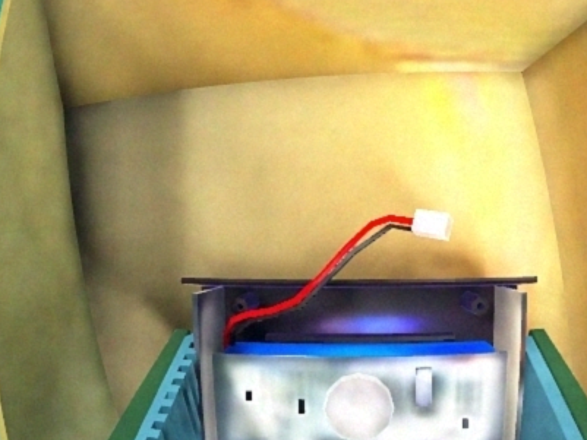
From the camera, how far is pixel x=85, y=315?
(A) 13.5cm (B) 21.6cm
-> (A) 13.5cm
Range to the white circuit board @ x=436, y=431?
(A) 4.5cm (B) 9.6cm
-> (B) 9.6cm
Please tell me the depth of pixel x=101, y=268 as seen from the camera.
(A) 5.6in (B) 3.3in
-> (A) 5.6in
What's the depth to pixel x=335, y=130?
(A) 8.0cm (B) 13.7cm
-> (B) 13.7cm
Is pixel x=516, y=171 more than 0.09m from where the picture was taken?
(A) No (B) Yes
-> (B) Yes
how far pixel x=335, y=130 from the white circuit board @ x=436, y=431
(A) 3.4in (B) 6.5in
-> (A) 3.4in
